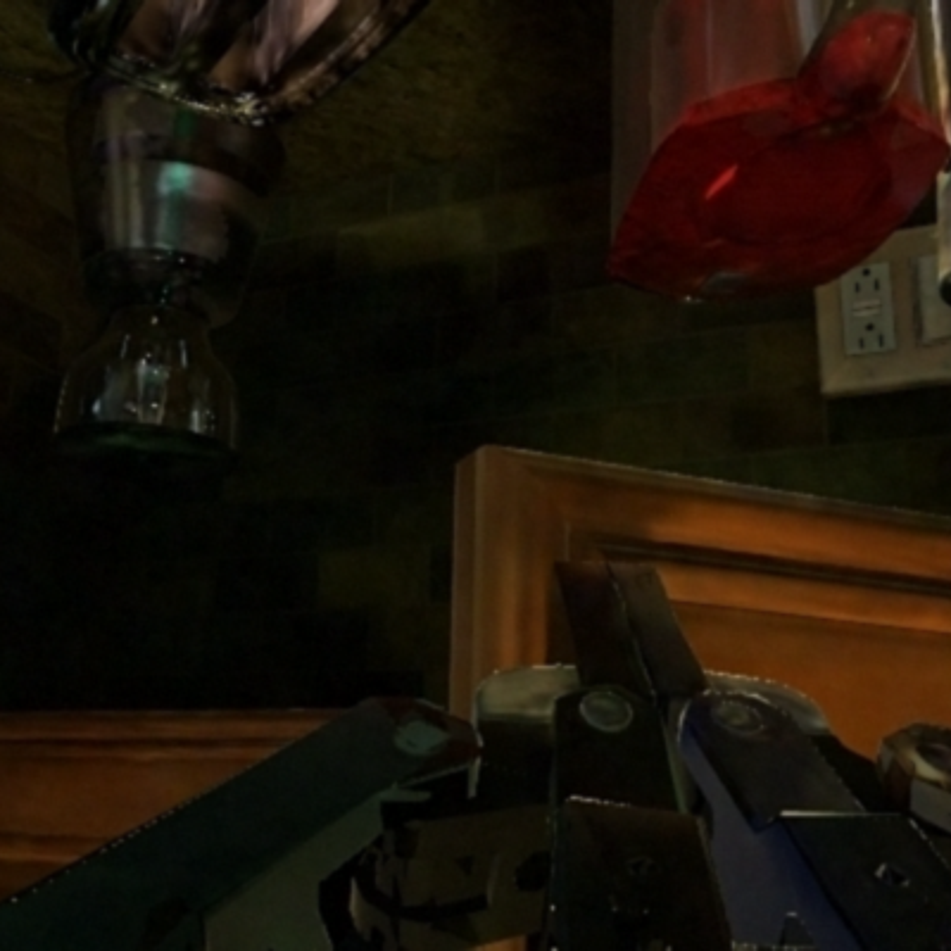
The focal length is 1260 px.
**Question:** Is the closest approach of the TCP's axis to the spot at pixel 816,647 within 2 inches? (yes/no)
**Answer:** yes

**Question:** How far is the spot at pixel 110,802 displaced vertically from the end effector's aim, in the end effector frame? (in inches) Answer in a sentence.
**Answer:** Shift 9.9 inches down to line up.

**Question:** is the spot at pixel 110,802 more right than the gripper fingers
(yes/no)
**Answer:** no

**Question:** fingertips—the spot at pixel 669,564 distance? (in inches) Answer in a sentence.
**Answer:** The gap is 0.9 inches.

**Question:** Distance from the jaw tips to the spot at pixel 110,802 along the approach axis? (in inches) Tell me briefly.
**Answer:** The spot at pixel 110,802: 13.2 inches.

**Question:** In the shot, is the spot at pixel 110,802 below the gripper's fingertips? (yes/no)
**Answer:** Yes.

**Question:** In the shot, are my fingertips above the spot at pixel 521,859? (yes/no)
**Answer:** Yes.

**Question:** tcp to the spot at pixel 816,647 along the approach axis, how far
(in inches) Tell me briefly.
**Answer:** Approximately 0.7 inches.

